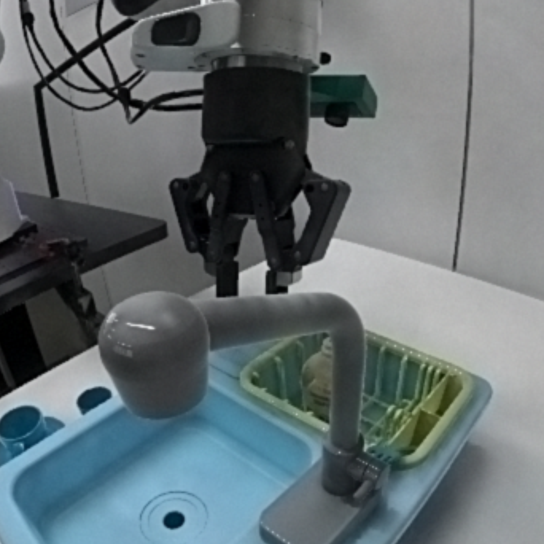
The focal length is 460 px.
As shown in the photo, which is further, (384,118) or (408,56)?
(384,118)

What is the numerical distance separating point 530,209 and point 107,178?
55.64 inches

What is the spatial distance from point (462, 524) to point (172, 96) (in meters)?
0.439

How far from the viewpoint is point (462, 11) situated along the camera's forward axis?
649 millimetres

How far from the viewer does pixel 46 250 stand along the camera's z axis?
0.657 m

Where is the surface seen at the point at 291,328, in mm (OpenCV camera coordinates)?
(7, 21, 173)

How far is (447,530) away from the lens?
342 mm

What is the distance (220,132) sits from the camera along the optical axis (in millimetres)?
287

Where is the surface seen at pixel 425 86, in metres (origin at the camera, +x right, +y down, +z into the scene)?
(0.265, -0.336, 0.749)

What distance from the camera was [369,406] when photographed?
0.442m

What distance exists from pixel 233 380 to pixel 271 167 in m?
0.198

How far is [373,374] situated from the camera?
463mm

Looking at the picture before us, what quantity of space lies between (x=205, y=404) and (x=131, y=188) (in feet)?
4.122

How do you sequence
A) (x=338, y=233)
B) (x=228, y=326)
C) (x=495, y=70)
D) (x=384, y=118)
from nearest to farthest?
(x=228, y=326) < (x=495, y=70) < (x=384, y=118) < (x=338, y=233)

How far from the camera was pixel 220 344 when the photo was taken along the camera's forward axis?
146mm

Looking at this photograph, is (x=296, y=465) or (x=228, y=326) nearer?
(x=228, y=326)

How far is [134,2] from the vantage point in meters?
0.305

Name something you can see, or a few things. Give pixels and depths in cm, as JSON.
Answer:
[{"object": "yellow toy plate rack", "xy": [415, 431], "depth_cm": 36.1}, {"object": "light blue toy sink", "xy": [104, 497], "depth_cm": 35.4}]
